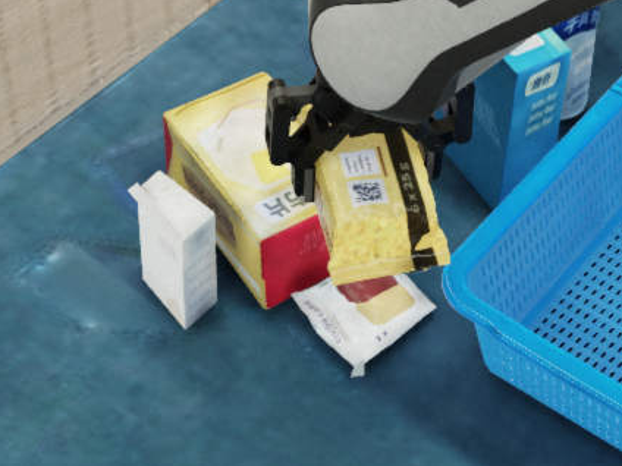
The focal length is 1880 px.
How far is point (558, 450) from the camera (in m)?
1.377
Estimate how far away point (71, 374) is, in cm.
140.0
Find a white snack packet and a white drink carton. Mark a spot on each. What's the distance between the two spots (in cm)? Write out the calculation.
White snack packet: at (358, 308), depth ~ 142.6 cm
White drink carton: at (182, 245), depth ~ 136.4 cm
Gap in the image plane ~ 13.6 cm
Depth gap = 142.6 - 136.4 = 6.2 cm
Total distance = sqrt(gap in the image plane**2 + depth gap**2) = sqrt(13.6**2 + 6.2**2) = 14.9 cm
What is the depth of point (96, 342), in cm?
142.2
